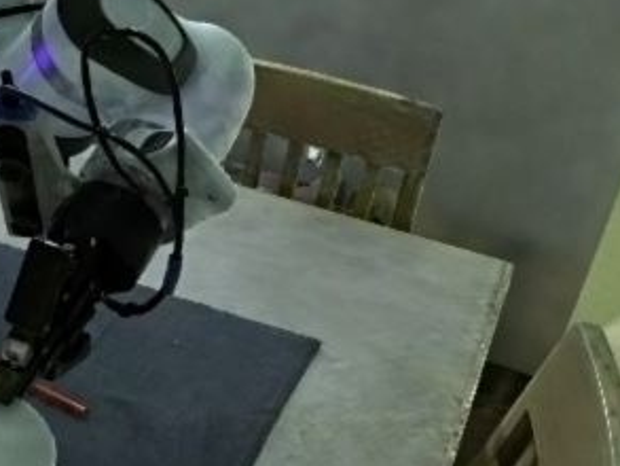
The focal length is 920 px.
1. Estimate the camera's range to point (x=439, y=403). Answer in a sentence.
I'd say 93.9 centimeters.
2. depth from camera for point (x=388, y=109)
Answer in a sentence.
I'd say 137.5 centimeters.
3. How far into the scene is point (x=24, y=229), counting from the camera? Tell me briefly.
Close to 70.2 centimeters.
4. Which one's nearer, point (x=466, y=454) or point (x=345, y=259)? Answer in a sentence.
Point (x=345, y=259) is closest.
